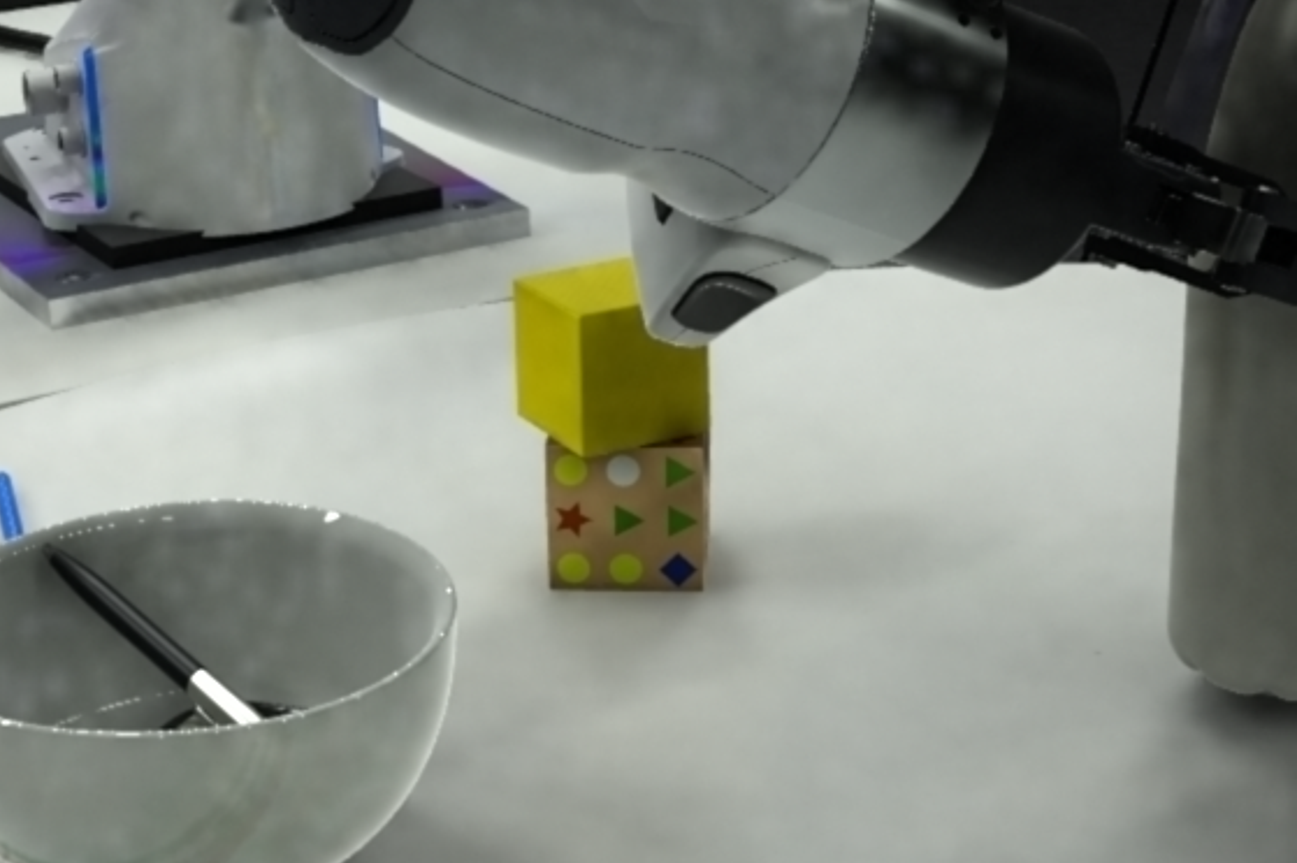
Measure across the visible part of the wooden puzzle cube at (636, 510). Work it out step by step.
True size ≈ 5.6 cm
Edges: (545, 510), (709, 510)
Size in pixels = 709 − 545 = 164 px
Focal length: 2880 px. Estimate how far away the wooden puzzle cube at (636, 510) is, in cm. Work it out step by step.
Depth = focal length × true size / size in pixels = 2880 × 5.6 / 164 = 98.3 cm
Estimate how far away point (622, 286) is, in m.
0.963
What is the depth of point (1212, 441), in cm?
84.5
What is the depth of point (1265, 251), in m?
0.755
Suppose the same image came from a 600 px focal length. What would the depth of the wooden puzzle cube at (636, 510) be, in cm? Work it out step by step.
Depth = focal length × true size / size in pixels = 600 × 5.6 / 164 = 20.5 cm
